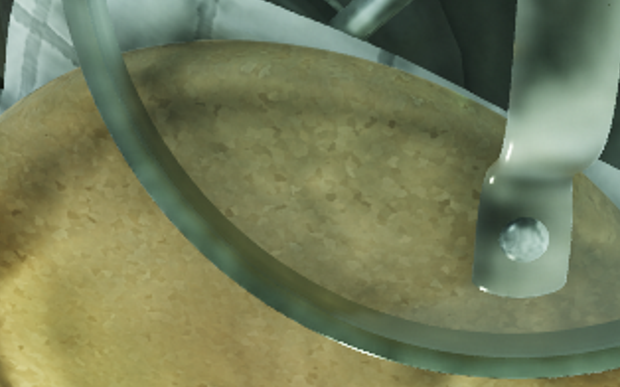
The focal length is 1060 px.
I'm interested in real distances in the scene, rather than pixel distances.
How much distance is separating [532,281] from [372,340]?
33 mm

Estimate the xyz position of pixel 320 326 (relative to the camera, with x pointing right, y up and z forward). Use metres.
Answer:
(0.002, -0.025, 0.199)

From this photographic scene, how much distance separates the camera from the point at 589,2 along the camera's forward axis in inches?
5.58

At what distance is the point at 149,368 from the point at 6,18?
0.108 metres

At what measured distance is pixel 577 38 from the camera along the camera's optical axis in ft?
0.471

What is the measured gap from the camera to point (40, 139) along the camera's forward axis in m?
0.217

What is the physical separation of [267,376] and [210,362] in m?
0.014

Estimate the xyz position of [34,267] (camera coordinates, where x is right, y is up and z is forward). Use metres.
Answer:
(-0.060, -0.016, 0.240)

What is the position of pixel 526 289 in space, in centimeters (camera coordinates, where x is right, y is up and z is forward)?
(3.9, -1.7, 18.8)

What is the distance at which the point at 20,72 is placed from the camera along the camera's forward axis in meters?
0.226

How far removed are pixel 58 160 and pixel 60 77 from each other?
0.66 inches

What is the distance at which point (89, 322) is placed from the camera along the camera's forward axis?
0.248 m

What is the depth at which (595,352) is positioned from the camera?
199 millimetres

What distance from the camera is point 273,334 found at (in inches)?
9.35

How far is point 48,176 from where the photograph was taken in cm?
22.2

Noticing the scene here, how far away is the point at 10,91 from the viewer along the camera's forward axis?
9.01 inches
